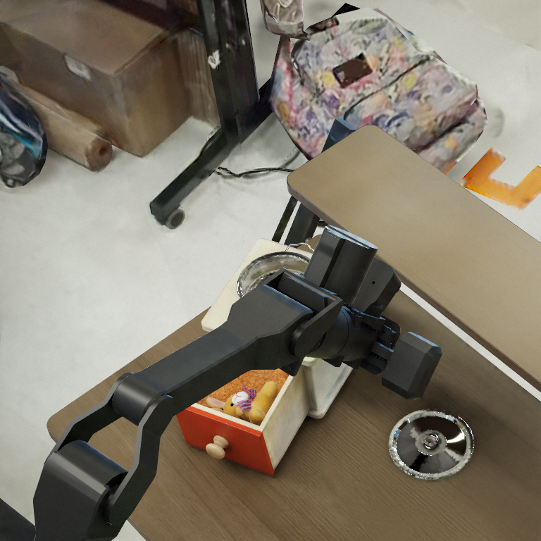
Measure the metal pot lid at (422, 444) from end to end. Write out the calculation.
Actual span ≈ 9.8 cm
Opposite edges: (388, 444), (474, 444)
Span in pixels = 474 - 388 = 86 px
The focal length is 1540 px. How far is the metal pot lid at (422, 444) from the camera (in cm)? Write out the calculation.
Depth = focal length * actual span / span in pixels = 1540 * 9.8 / 86 = 175.5 cm
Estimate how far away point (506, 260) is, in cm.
177.6
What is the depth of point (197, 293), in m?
2.936
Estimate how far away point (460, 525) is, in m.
1.698
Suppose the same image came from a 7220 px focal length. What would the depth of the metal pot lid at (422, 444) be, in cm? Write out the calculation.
Depth = focal length * actual span / span in pixels = 7220 * 9.8 / 86 = 822.7 cm
